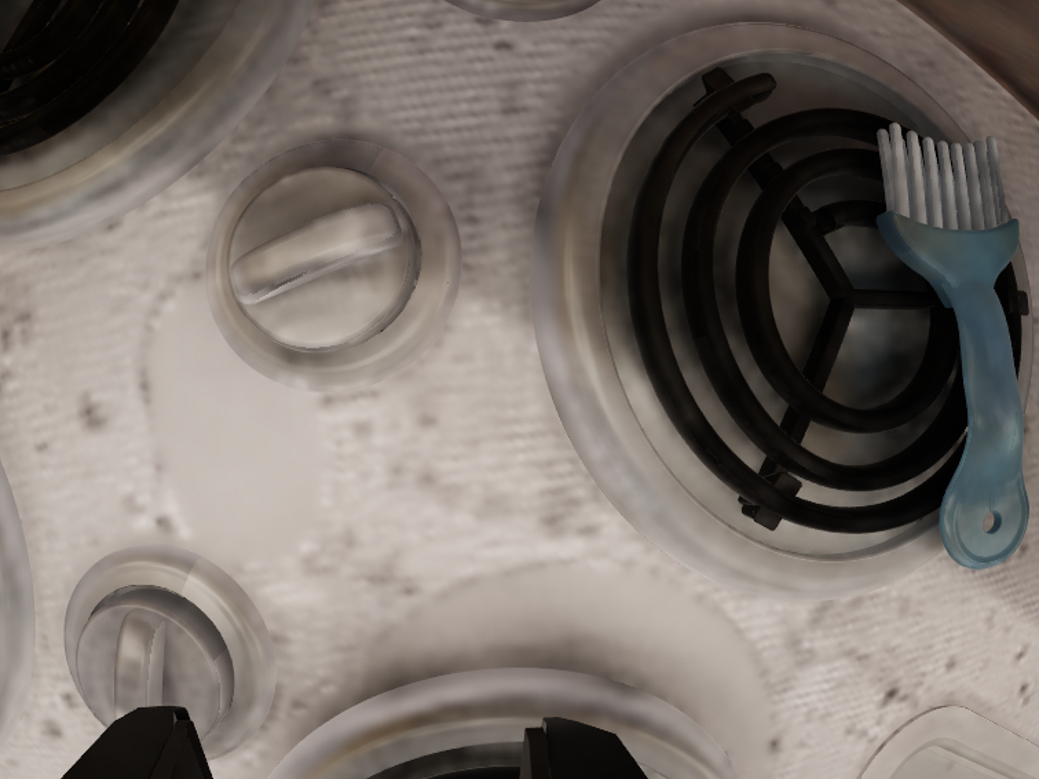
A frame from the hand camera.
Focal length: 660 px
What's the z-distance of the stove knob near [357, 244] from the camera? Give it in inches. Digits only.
4.4
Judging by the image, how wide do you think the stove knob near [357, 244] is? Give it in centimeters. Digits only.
3.6
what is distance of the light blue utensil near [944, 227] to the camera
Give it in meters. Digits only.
0.104
